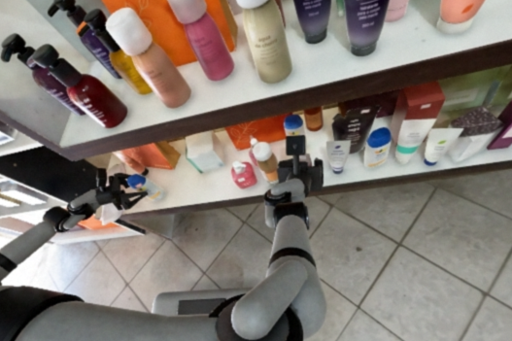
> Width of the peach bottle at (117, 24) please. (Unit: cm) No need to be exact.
6cm.
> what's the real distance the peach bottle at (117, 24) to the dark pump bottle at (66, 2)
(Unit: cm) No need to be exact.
22cm.
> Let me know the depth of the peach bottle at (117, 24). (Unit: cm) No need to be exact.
38cm.
